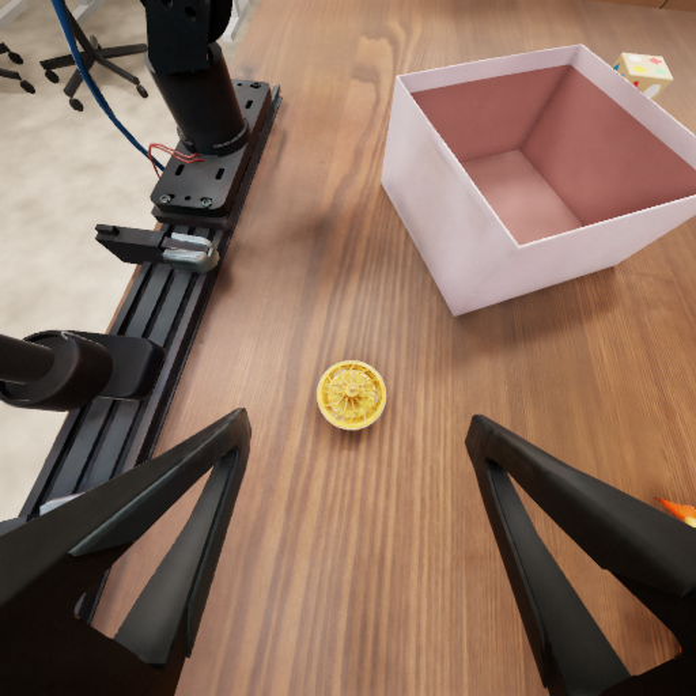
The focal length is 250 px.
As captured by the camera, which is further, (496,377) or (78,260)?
(78,260)

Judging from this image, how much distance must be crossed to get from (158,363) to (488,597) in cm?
28.4

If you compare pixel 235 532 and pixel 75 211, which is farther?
pixel 75 211

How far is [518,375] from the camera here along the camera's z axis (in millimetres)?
219

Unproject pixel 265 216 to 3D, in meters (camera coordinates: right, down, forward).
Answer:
(-0.089, -0.142, 0.274)

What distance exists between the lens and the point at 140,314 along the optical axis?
0.216m

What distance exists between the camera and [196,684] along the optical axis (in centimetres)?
14.9

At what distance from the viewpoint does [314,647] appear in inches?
6.15

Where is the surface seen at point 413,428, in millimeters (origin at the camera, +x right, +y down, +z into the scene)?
(53, 65, 202)

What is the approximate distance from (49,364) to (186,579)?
177 mm

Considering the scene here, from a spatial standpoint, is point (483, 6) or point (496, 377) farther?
point (483, 6)

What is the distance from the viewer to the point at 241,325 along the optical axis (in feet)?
0.753

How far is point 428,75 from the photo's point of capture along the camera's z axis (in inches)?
8.53

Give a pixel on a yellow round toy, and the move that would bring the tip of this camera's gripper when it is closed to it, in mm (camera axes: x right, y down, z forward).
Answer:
(339, 389), offset (-11, 1, 90)

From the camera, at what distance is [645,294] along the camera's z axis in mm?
251

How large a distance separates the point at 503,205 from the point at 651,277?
16.3cm

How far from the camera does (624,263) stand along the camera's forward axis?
0.264 m

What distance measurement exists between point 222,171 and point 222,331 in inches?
6.29
